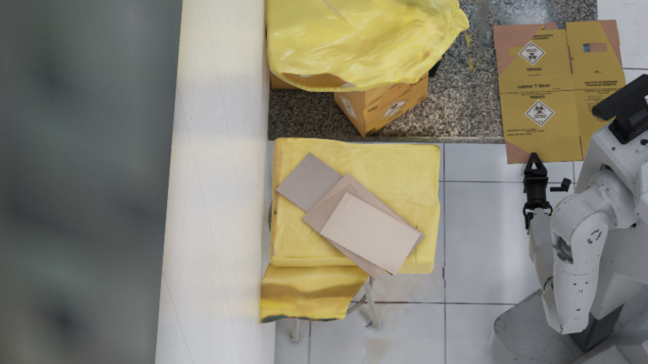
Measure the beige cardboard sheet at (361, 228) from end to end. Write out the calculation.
Physical span ≈ 25.0 cm
Edge pixels: (332, 212), (408, 254)
Span in the image = sqrt((408 - 332)^2 + (254 - 212)^2) = 87 px
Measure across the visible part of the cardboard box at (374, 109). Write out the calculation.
Physical span ≈ 25.1 cm
Edge pixels: (346, 116), (426, 98)
Span in the image = sqrt((426 - 346)^2 + (116 - 98)^2) = 82 px
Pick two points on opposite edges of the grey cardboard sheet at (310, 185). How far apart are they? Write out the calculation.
Physical span ≈ 12.0 cm
Edge pixels: (293, 169), (323, 196)
Span in the image = sqrt((323 - 293)^2 + (196 - 169)^2) = 40 px
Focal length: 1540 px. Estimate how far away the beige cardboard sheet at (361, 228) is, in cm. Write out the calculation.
Distance = focal length * physical span / span in the image = 1540 * 25.0 / 87 = 442.5 cm
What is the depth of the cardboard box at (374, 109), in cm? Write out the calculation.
Distance = focal length * physical span / span in the image = 1540 * 25.1 / 82 = 471.4 cm
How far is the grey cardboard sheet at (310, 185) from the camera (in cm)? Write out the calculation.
Distance = focal length * physical span / span in the image = 1540 * 12.0 / 40 = 462.0 cm
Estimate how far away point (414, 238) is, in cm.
441.2
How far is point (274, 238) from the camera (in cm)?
441.5
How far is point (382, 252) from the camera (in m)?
4.387
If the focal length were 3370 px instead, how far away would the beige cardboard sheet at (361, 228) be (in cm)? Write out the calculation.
Distance = focal length * physical span / span in the image = 3370 * 25.0 / 87 = 968.4 cm
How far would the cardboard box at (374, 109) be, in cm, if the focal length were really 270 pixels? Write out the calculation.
Distance = focal length * physical span / span in the image = 270 * 25.1 / 82 = 82.6 cm
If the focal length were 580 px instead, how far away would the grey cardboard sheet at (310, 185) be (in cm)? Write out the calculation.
Distance = focal length * physical span / span in the image = 580 * 12.0 / 40 = 174.0 cm
